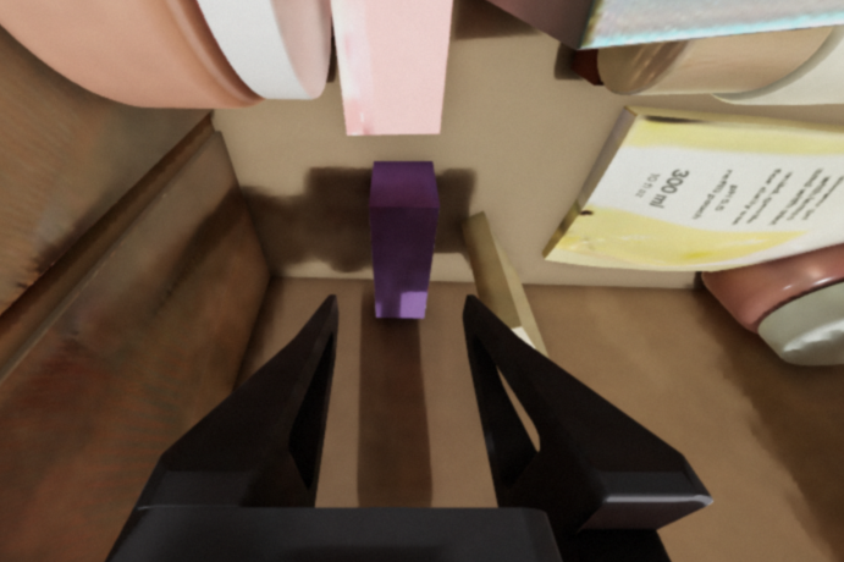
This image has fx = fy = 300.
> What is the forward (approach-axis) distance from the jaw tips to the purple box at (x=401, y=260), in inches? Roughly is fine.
2 in
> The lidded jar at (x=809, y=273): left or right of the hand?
Right
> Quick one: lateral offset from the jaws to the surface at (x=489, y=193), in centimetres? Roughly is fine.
Right: 7 cm
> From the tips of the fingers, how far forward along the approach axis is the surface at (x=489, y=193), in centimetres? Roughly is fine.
10 cm
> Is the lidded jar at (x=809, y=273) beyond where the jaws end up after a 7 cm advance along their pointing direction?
No
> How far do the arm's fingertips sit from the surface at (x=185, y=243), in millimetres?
115 mm
